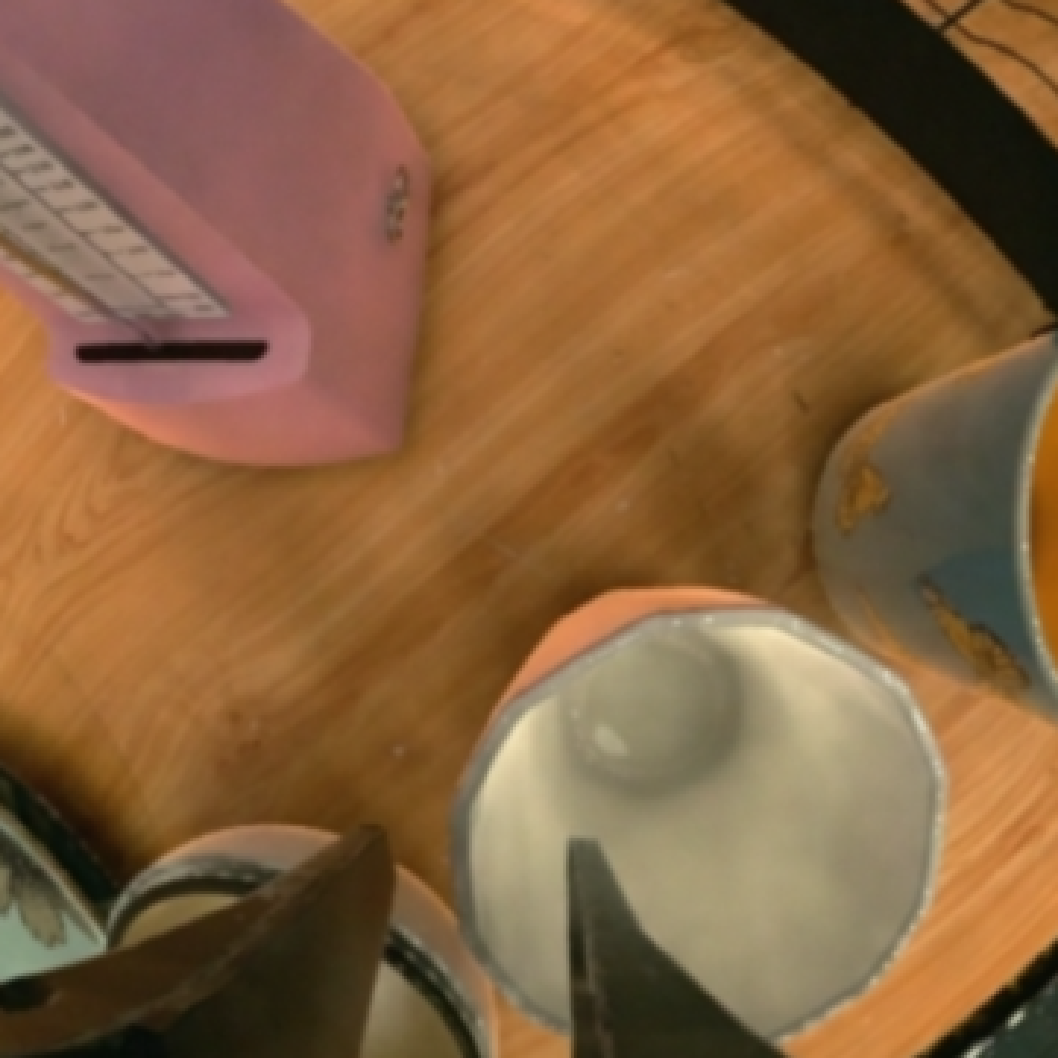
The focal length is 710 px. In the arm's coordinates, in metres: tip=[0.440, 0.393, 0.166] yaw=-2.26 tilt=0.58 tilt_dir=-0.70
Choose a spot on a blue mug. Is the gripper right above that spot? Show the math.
Blue mug: pixel (1006, 578)
Going straight down, the gripper lands at: (517, 706)
Gap right in the picture ≈ 0.085 m
Gap up in the picture ≈ 0.039 m
Picture right, in the arm's axes = (cos(yaw), sin(yaw)) = (cos(-2.26), sin(-2.26)) = (-0.636, -0.772)
Picture up, in the arm's axes = (-sin(yaw), cos(yaw)) = (0.772, -0.636)
Move = gap right · picture right + gap up · picture up = 0.085 · (-0.636, -0.772) + 0.039 · (0.772, -0.636) = (-0.024, -0.090) m
Target = tip + move = (0.440, 0.393) + (-0.024, -0.090) = (0.416, 0.303) m
Distance to move = √((-0.024)² + (-0.090)²) = 0.093 m
Lined up (within 0.02 m)? 0.093 ≥ 0.02, so no
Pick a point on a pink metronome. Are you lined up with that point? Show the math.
Pink metronome: pixel (98, 74)
Going straight down, the gripper lands at: (517, 706)
Gap right in the picture ≈ -0.052 m
Gap up in the picture ≈ 0.114 m
Picture right, in the arm's axes = (cos(yaw), sin(yaw)) = (cos(-2.26), sin(-2.26)) = (-0.636, -0.772)
Picture up, in the arm's axes = (-sin(yaw), cos(yaw)) = (0.772, -0.636)
Move = gap right · picture right + gap up · picture up = -0.052 · (-0.636, -0.772) + 0.114 · (0.772, -0.636) = (0.121, -0.032) m
Target = tip + move = (0.440, 0.393) + (0.121, -0.032) = (0.561, 0.361) m
Distance to move = √(0.121² + (-0.032)²) = 0.125 m
Lined up (within 0.02 m)? 0.125 ≥ 0.02, so no
